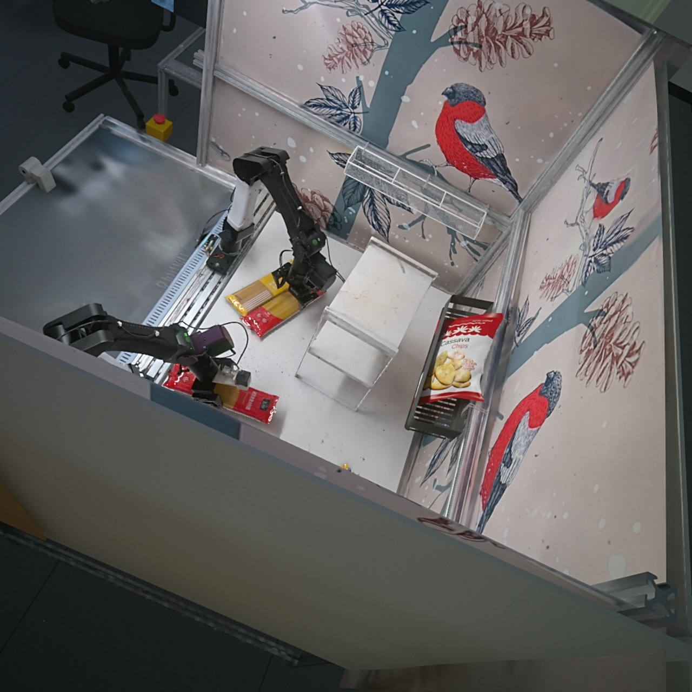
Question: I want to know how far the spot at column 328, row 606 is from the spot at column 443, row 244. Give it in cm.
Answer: 131

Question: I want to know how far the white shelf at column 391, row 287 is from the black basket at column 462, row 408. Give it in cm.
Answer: 38

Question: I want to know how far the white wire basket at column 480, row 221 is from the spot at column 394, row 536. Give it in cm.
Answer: 135

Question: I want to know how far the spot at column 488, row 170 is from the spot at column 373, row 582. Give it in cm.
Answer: 129

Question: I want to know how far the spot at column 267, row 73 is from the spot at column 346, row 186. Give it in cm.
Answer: 41

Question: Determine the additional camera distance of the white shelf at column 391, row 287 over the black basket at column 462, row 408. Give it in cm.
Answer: 19

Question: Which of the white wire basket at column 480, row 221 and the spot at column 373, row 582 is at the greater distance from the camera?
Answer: white wire basket at column 480, row 221

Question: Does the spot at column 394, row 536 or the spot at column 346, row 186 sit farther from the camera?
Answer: spot at column 346, row 186

